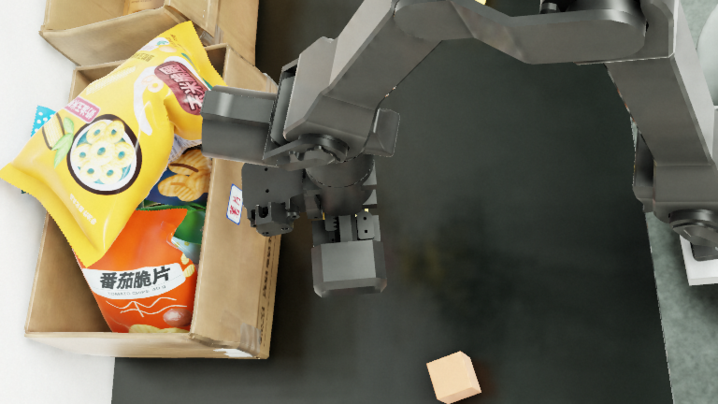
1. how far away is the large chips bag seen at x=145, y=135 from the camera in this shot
775mm
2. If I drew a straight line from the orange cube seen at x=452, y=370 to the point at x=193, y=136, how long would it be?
330mm
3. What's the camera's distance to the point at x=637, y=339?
761mm
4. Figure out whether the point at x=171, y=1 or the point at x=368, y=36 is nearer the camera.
the point at x=368, y=36
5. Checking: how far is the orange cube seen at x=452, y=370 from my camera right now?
779mm
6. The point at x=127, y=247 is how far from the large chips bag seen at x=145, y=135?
125mm
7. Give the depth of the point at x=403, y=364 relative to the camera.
836mm
